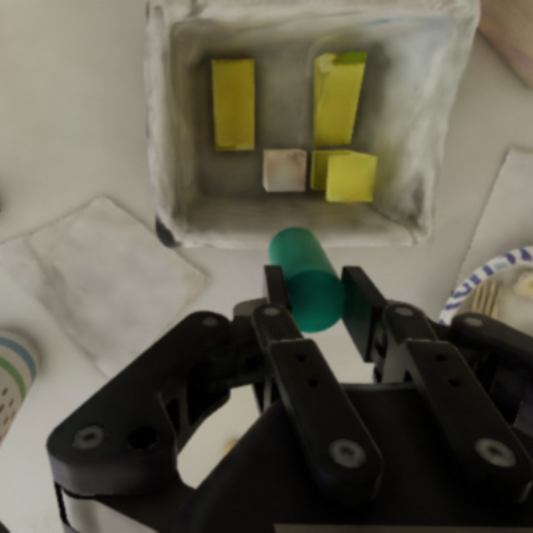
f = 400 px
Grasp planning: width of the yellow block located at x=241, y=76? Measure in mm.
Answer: About 29 millimetres
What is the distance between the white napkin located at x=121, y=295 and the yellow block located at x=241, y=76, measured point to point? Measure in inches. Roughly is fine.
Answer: About 8 inches
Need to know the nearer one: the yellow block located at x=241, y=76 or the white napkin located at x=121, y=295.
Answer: The yellow block
